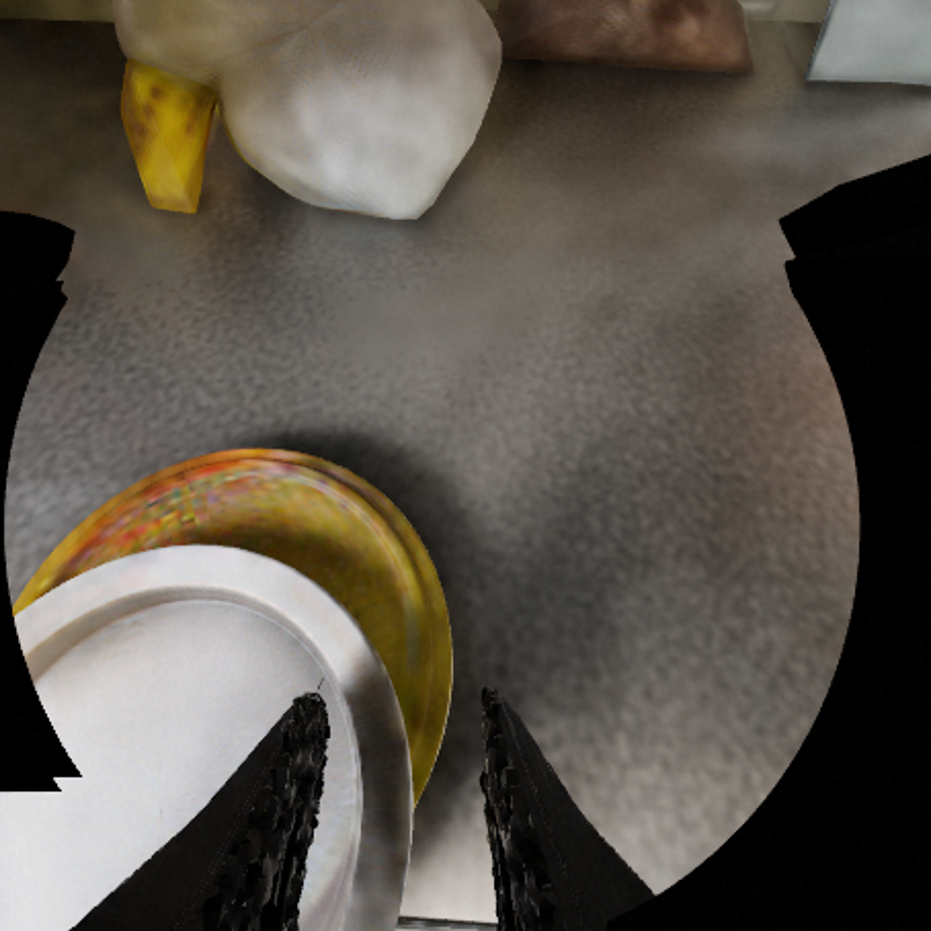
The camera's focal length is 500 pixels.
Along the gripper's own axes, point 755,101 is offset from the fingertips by 189 millimetres right, 170 millimetres up and 247 millimetres forward.
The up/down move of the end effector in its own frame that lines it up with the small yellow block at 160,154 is 131 millimetres up.
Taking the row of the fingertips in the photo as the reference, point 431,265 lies above it.
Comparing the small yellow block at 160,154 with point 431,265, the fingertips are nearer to point 431,265.
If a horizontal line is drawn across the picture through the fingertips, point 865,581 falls above it.
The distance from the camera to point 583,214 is 233 millimetres.
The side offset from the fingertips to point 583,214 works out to 78 millimetres right.
